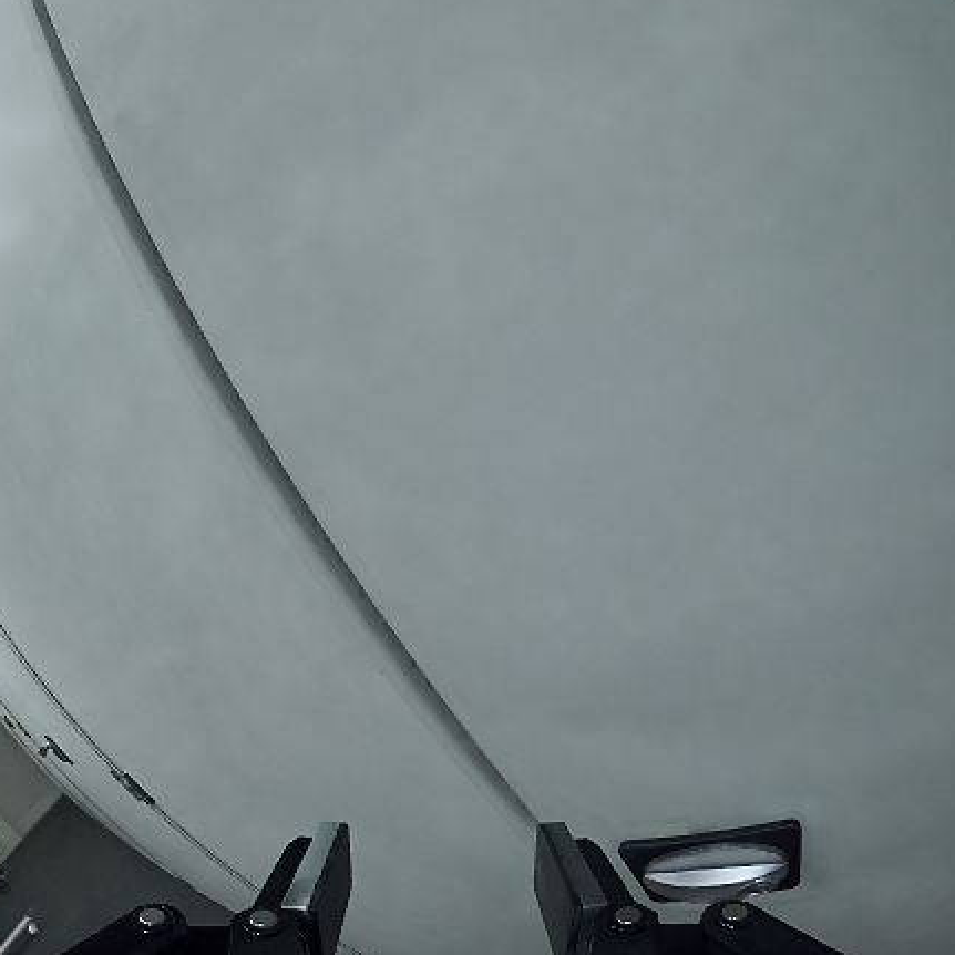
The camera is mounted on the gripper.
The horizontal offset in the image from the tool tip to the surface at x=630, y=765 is seven centimetres to the right.
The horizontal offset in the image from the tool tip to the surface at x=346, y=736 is four centimetres to the left.
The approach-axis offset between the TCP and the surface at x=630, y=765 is five centimetres.
